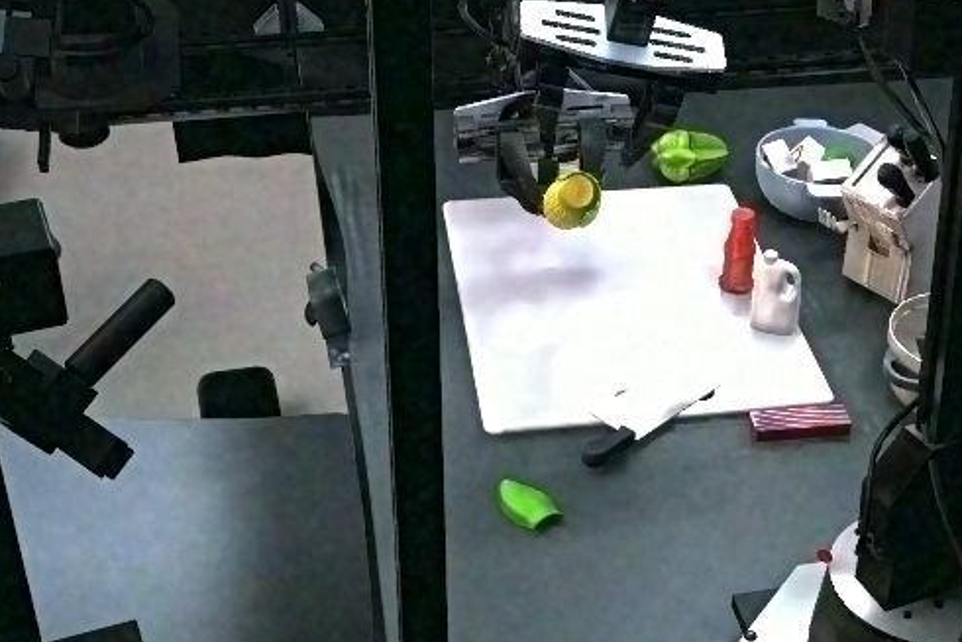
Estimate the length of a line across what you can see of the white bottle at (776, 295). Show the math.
True size ≈ 6.5 cm
Edges: (771, 333), (781, 259)
Size in pixels = √((781 - 771)² + (333 - 259)²) = 75 px
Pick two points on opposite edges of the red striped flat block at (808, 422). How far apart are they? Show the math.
True size ≈ 7.9 cm
Edges: (750, 427), (849, 419)
Size in pixels = √((849 - 750)² + (427 - 419)²) = 99 px
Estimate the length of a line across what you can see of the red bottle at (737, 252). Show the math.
True size ≈ 7.7 cm
Edges: (735, 294), (740, 208)
Size in pixels = √((740 - 735)² + (294 - 208)²) = 86 px
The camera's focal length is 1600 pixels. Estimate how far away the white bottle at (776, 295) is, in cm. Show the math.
Distance = focal length · true size / size in pixels = 1600 · 6.5 / 75 = 138.7 cm
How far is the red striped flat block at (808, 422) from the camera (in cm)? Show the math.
Distance = focal length · true size / size in pixels = 1600 · 7.9 / 99 = 127.7 cm
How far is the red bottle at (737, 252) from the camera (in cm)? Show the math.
Distance = focal length · true size / size in pixels = 1600 · 7.7 / 86 = 143.3 cm
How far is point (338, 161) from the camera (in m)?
1.570
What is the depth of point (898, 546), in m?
0.904
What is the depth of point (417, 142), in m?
0.561
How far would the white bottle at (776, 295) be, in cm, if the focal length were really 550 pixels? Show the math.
Distance = focal length · true size / size in pixels = 550 · 6.5 / 75 = 47.7 cm
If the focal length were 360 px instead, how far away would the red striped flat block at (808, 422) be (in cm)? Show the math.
Distance = focal length · true size / size in pixels = 360 · 7.9 / 99 = 28.7 cm
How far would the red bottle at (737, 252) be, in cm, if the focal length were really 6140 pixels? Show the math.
Distance = focal length · true size / size in pixels = 6140 · 7.7 / 86 = 549.7 cm
